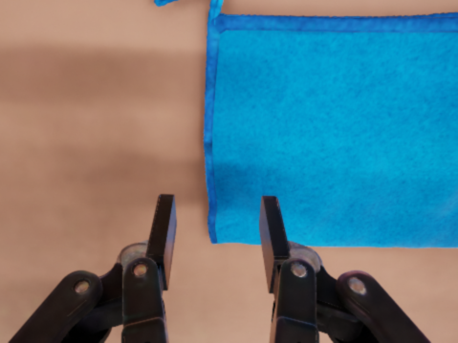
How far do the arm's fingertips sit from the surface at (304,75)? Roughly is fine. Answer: around 3 inches
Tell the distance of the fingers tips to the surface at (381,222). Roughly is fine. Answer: around 5 inches
